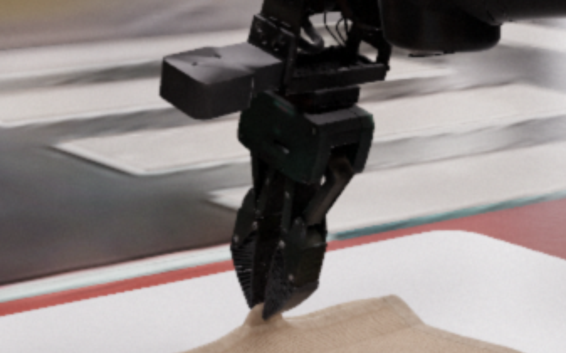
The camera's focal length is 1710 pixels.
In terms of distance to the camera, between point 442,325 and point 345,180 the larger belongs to point 442,325.
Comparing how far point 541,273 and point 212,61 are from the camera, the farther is point 541,273.
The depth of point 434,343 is 1.31 meters.
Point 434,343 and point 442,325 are 0.06 meters apart.
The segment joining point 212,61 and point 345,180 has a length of 0.14 meters.
